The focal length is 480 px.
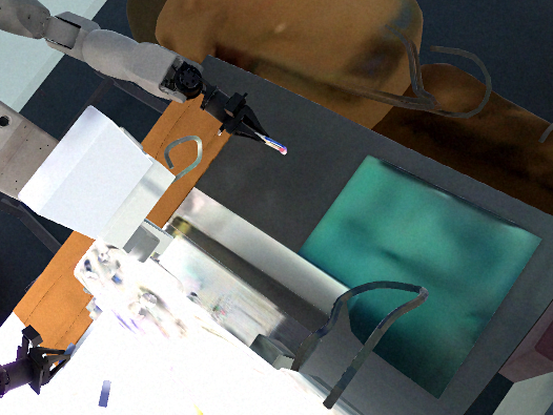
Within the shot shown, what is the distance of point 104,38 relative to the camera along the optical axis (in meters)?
1.120

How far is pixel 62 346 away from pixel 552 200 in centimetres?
134.4

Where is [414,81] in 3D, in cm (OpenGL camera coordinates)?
(37.5, 34.6, -136.2)

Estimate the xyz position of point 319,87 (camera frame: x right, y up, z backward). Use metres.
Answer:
(0.122, 0.354, -1.435)

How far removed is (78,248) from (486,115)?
124.8 centimetres

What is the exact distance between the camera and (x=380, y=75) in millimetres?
1421

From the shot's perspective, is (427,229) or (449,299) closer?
(449,299)

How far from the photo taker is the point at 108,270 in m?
0.832

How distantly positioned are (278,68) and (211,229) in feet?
2.010

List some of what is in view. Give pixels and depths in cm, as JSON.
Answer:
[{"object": "pale curved cord", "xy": [549, 129], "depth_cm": 138.8}, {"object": "teal mat", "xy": [447, 234], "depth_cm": 98.7}, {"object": "dark cable", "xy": [335, 308], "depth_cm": 85.3}]

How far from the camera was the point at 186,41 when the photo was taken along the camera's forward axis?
1.658 meters

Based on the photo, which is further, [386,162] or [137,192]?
[386,162]

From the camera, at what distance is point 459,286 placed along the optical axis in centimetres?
94.6

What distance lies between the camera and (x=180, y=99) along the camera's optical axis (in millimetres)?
1047

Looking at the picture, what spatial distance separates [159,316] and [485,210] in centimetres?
66.2

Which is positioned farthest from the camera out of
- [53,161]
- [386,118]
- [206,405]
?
[386,118]

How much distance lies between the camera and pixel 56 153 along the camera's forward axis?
0.604 metres

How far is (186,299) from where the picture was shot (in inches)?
32.88
